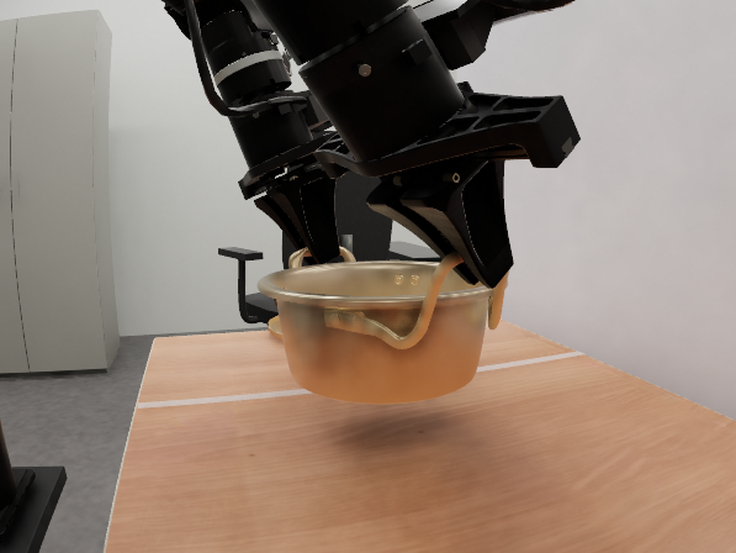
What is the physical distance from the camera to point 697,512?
0.232 m

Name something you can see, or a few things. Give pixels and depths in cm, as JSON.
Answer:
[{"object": "gold pot", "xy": [327, 335], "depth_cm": 29.3}]

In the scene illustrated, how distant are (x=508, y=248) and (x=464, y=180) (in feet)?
0.206

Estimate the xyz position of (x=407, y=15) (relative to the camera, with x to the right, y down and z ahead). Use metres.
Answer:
(0.016, -0.104, 0.192)

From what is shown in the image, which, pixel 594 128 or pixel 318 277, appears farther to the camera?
pixel 594 128

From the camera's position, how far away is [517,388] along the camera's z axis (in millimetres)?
439

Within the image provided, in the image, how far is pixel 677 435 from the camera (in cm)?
32.8

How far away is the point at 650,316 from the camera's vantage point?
17.20 inches

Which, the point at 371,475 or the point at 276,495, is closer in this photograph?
the point at 276,495

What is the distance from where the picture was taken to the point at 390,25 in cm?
18.6

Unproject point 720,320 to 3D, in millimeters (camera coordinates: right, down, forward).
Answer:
(287, 34, 359)

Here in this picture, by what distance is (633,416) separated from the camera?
36.6 centimetres

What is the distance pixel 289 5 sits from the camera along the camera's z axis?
0.178 meters

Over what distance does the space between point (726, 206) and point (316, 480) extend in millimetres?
367

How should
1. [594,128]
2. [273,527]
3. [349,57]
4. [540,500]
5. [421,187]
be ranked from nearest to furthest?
[349,57] → [421,187] → [273,527] → [540,500] → [594,128]

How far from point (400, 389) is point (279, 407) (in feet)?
0.473

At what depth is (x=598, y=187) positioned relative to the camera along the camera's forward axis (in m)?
0.496

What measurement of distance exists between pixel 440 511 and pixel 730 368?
27.3 cm
